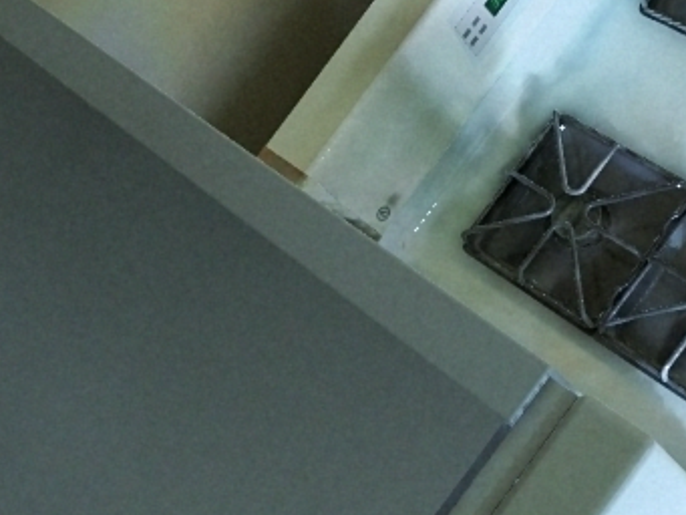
1. Distance between the spot at pixel (290, 234) and the spot at pixel (393, 473) please
Give it in inches. No need to be exact.
7 inches
2. Check if the spot at pixel (393, 473) is closer to camera than the spot at pixel (429, 270). True or false?
True
3. I want to know how far the spot at pixel (103, 85) is from the spot at pixel (135, 453). Give it in inches. No need to be exact.
11 inches
4. Which is closest to the camera between the spot at pixel (135, 453) and the spot at pixel (552, 111)?
The spot at pixel (135, 453)
5. distance the spot at pixel (552, 111) and the spot at pixel (429, 270)
Give it in inches. No need to be exact.
11 inches
6. What's the camera's distance to the spot at pixel (290, 234) in inches? No need to be exact.
31 inches
7. Tell me how far into the scene the spot at pixel (3, 495) sits, measured from the camera. Give it in inches. No need to be exact.
32 inches
8. From where this photo was taken, how far away is the spot at pixel (103, 85) in inches? No need to be exact.
35 inches
